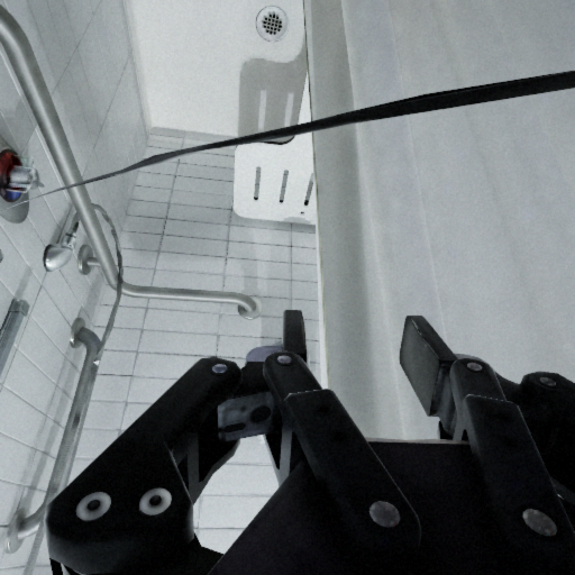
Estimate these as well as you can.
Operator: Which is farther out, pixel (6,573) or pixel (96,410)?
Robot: pixel (96,410)
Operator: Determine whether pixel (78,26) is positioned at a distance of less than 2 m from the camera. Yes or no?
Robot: yes
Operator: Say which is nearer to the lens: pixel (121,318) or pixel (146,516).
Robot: pixel (146,516)
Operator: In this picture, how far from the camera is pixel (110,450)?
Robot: 0.080 m
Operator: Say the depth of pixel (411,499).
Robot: 0.076 m
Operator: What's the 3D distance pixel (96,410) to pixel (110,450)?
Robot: 1.161 m
